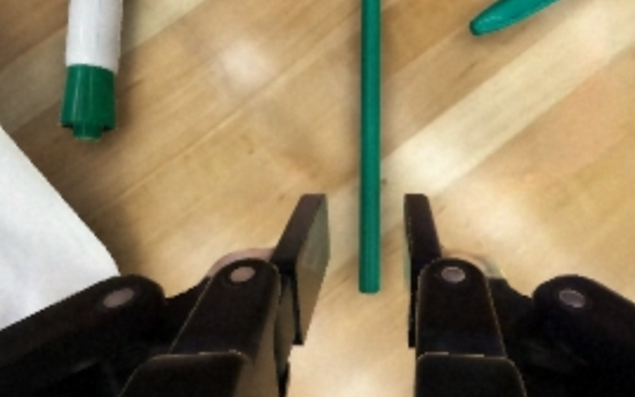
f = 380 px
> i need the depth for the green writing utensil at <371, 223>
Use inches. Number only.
6
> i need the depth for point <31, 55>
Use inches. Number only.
7
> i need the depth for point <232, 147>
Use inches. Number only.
7
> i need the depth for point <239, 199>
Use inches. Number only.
7
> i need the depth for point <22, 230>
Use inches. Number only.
7
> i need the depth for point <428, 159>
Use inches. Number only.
6
